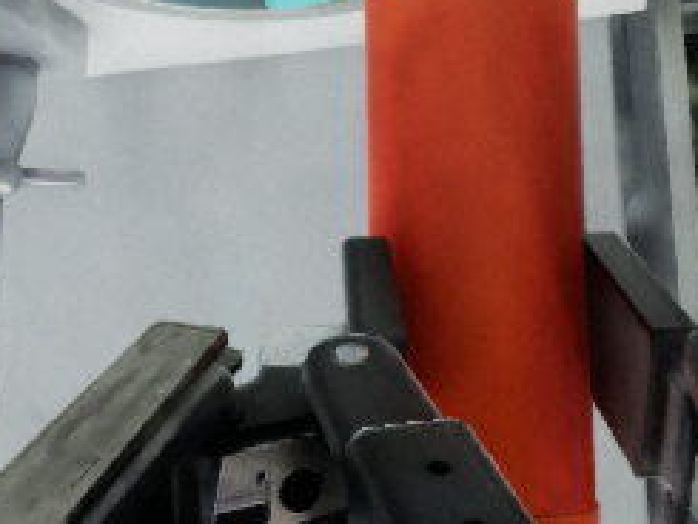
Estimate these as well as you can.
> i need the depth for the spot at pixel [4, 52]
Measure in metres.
0.361 metres
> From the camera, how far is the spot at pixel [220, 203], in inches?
16.8 inches
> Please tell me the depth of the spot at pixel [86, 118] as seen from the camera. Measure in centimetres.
44.6 centimetres
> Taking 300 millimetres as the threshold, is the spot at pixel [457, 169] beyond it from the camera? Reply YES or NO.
NO
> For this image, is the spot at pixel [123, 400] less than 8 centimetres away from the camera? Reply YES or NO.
NO
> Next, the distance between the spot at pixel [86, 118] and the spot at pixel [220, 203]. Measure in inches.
3.0 inches
